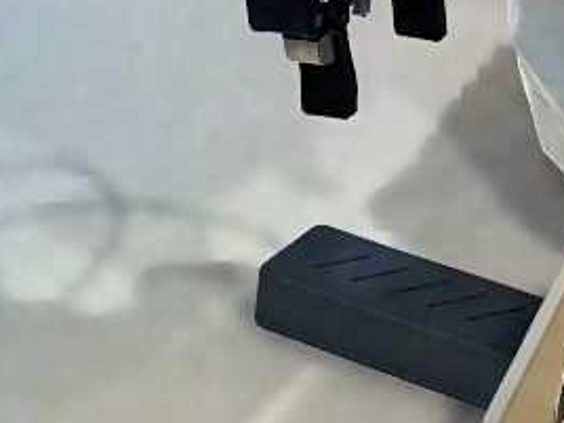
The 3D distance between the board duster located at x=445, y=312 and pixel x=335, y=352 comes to 0.05 meters.
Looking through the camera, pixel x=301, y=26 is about 1.29 meters away.
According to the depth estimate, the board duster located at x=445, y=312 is 1.38 meters from the camera.
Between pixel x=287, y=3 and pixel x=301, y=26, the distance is 0.01 meters.
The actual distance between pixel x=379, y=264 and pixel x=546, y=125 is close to 0.13 meters.
